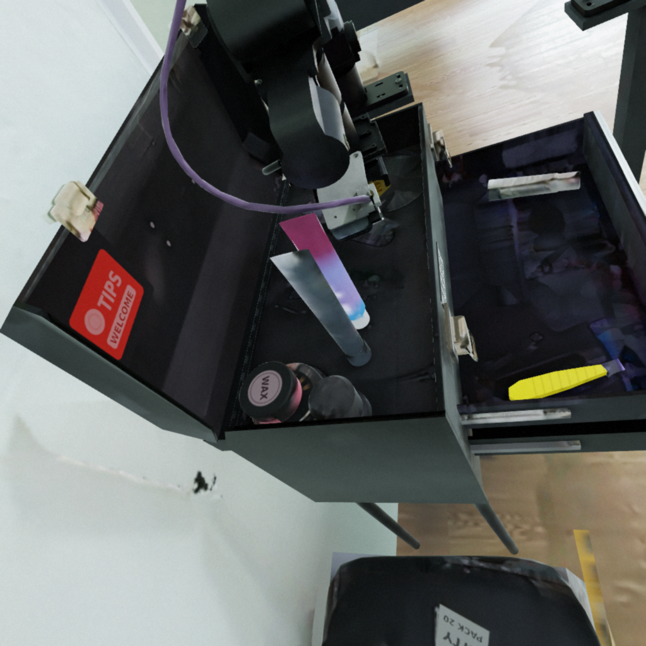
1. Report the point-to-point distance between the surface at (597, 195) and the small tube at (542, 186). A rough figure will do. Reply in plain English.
The distance from the surface at (597, 195) to the small tube at (542, 186) is 6 centimetres.
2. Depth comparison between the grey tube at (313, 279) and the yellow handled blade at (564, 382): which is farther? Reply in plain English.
Of the two, the grey tube at (313, 279) and the yellow handled blade at (564, 382), the farther is the yellow handled blade.
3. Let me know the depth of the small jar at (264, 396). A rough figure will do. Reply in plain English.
Seen from the camera, the small jar at (264, 396) lies at a depth of 41 centimetres.
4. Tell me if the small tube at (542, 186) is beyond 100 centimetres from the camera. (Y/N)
N
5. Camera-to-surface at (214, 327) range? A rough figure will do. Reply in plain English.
Looking through the camera, the surface at (214, 327) is about 48 centimetres away.
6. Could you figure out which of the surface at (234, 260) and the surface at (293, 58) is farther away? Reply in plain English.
Of the surface at (234, 260) and the surface at (293, 58), the one farther from the camera is the surface at (234, 260).
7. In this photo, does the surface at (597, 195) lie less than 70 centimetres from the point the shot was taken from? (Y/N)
Y
